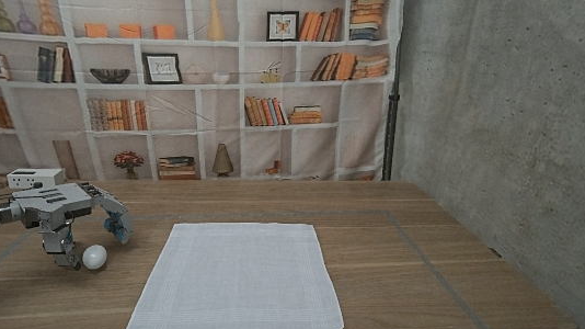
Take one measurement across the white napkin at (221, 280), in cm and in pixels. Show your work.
Physical size ~ 40.8 cm
Edges: (145, 283), (329, 277)
Apparent size = sqrt((329 - 145)**2 + (283 - 277)**2) = 184 px
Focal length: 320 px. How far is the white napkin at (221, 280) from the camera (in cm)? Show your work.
Depth = focal length * physical size / apparent size = 320 * 40.8 / 184 = 71.0 cm
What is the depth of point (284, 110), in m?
1.196
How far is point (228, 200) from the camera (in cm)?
108.5
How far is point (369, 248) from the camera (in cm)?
88.0
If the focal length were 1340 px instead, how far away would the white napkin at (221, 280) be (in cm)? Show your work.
Depth = focal length * physical size / apparent size = 1340 * 40.8 / 184 = 297.1 cm
